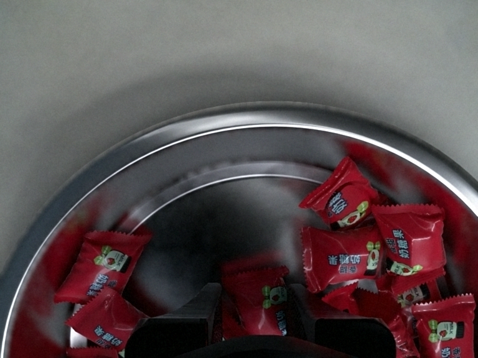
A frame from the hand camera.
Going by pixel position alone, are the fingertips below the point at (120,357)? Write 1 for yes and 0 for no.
0.
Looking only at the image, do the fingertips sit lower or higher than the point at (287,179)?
Lower.
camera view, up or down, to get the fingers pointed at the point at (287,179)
Up.
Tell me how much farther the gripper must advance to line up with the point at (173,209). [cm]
~1.1cm.
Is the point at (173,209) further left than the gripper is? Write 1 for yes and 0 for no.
1
